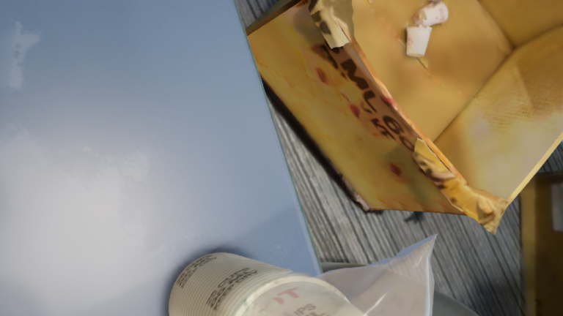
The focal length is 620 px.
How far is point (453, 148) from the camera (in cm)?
130.6
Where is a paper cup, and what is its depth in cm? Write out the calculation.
Location: (419, 34)
Endpoints: (419, 24), (419, 56)
Apparent size = 56 - 24 = 32 px
True size ~ 7.3 cm
Distance from the camera = focal length * true size / apparent size = 620 * 7.3 / 32 = 141.4 cm
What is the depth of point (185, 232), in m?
0.336
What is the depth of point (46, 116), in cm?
31.6
